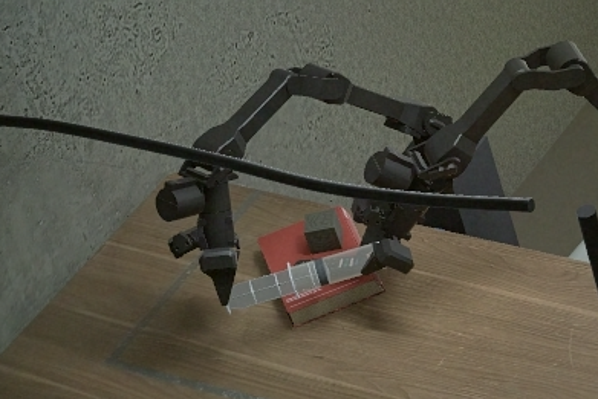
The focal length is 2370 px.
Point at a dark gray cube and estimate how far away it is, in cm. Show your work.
Location: (328, 220)
Edges: (319, 211), (327, 252)
Size in the image = √((327 - 319)² + (252 - 211)²) = 42 px
Physical size ≈ 7.4 cm
Depth = focal length × physical size / size in the image = 2370 × 7.4 / 42 = 417.6 cm
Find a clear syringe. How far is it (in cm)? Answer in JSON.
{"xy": [291, 280], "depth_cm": 399.4}
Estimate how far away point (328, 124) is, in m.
4.956
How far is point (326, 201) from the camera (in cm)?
500.6
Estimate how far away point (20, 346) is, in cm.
425.9
